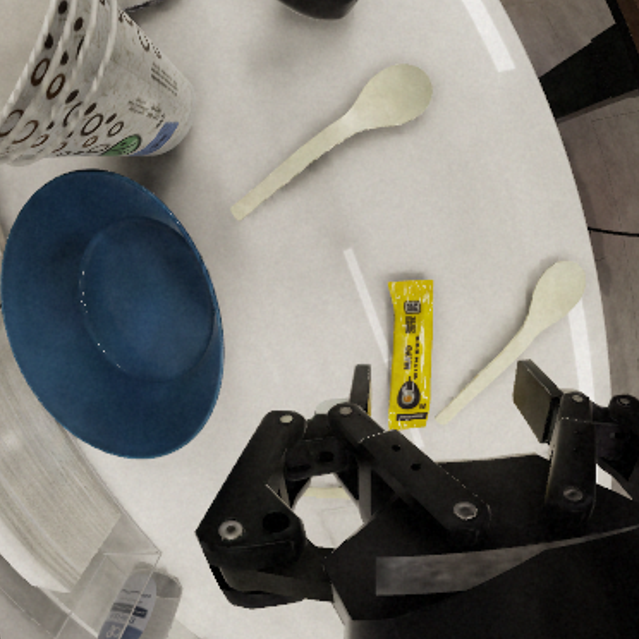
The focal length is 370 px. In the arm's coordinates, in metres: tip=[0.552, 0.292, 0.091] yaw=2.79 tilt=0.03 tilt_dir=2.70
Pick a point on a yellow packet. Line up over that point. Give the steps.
Yellow packet: pixel (416, 397)
Going straight down, the gripper lands at: (421, 332)
Error right in the picture ≈ -0.001 m
Error up in the picture ≈ -0.046 m
Picture right, in the arm's axes = (cos(yaw), sin(yaw)) = (cos(2.79), sin(2.79)) = (-0.939, 0.344)
Picture up, in the arm's axes = (-sin(yaw), cos(yaw)) = (-0.344, -0.939)
Move = error right × picture right + error up × picture up = -0.001 × (-0.939, 0.344) + (-0.046) × (-0.344, -0.939) = (0.017, 0.043) m
Goal = tip + move = (0.552, 0.292) + (0.017, 0.043) = (0.569, 0.335) m
Distance to move = √(0.017² + 0.043²) = 0.046 m
Lined up already (within 0.02 m)? 0.046 ≥ 0.02, so no
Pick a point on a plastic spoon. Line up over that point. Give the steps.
Plastic spoon: pixel (390, 93)
Going straight down, the gripper lands at: (421, 332)
Error right in the picture ≈ -0.016 m
Error up in the picture ≈ 0.149 m
Picture right, in the arm's axes = (cos(yaw), sin(yaw)) = (cos(2.79), sin(2.79)) = (-0.939, 0.344)
Picture up, in the arm's axes = (-sin(yaw), cos(yaw)) = (-0.344, -0.939)
Move = error right × picture right + error up × picture up = -0.016 × (-0.939, 0.344) + 0.149 × (-0.344, -0.939) = (-0.036, -0.145) m
Goal = tip + move = (0.552, 0.292) + (-0.036, -0.145) = (0.516, 0.147) m
Distance to move = √((-0.036)² + (-0.145)²) = 0.149 m
Lined up already (within 0.02 m)? 0.149 ≥ 0.02, so no
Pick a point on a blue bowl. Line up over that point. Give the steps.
Blue bowl: pixel (79, 337)
Going straight down, the gripper lands at: (421, 332)
Error right in the picture ≈ -0.250 m
Error up in the picture ≈ 0.001 m
Picture right, in the arm's axes = (cos(yaw), sin(yaw)) = (cos(2.79), sin(2.79)) = (-0.939, 0.344)
Picture up, in the arm's axes = (-sin(yaw), cos(yaw)) = (-0.344, -0.939)
Move = error right × picture right + error up × picture up = -0.250 × (-0.939, 0.344) + 0.001 × (-0.344, -0.939) = (0.234, -0.087) m
Goal = tip + move = (0.552, 0.292) + (0.234, -0.087) = (0.786, 0.205) m
Distance to move = √(0.234² + (-0.087)²) = 0.250 m
Lined up already (within 0.02 m)? 0.250 ≥ 0.02, so no
